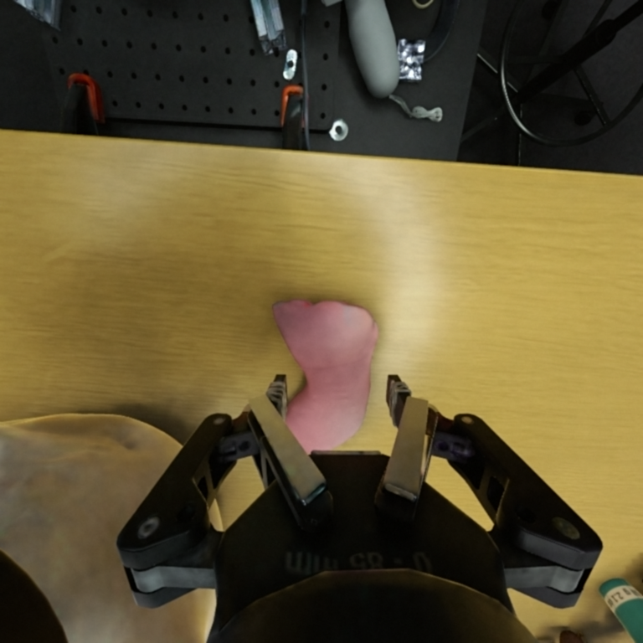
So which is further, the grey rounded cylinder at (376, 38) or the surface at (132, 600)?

The grey rounded cylinder at (376, 38).

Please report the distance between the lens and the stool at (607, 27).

62 cm.

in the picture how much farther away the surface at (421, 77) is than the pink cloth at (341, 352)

8 cm.

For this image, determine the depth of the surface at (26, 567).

9 cm.

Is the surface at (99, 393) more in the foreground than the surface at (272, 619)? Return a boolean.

False

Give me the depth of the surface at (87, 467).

13 cm.

